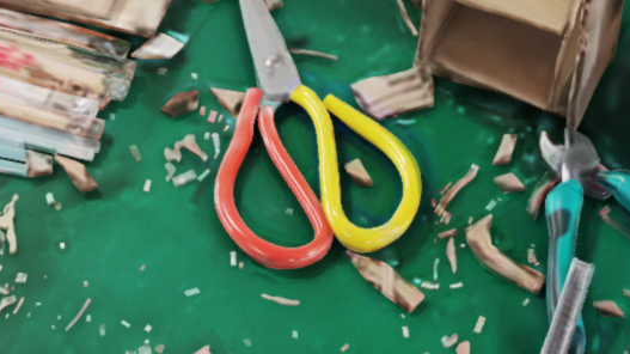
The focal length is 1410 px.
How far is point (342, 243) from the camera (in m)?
0.771
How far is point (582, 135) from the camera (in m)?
0.823
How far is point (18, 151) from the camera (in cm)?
80.8
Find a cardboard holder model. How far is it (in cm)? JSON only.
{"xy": [514, 8], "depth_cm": 79.4}
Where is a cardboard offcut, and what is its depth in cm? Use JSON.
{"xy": [481, 231], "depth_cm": 78.2}
